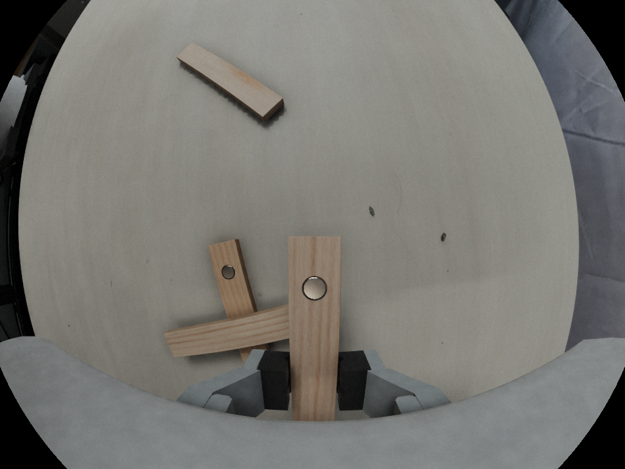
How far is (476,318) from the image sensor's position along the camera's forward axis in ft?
0.43

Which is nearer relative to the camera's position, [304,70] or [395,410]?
[395,410]

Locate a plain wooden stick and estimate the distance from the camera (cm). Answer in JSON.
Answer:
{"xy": [213, 69], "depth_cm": 12.5}

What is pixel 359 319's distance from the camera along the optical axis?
0.435 feet

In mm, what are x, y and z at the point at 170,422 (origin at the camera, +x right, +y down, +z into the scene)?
(-25, 33, 26)

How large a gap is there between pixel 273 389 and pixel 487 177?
0.18 m

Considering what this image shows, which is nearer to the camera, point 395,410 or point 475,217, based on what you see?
point 395,410

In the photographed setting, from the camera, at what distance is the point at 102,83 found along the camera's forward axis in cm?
13.3

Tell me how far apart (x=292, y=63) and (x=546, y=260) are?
10.31 inches

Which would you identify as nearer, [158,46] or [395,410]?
[395,410]

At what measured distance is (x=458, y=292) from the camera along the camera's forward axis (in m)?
0.13

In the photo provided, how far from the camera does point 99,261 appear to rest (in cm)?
13.4

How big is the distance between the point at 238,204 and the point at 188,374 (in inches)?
5.12

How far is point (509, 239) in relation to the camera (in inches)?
5.17

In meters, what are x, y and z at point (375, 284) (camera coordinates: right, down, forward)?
(0.037, 0.030, 0.132)

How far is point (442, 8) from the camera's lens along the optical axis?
13.0cm

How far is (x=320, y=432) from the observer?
0.098 ft

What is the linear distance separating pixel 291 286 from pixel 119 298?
15.8cm
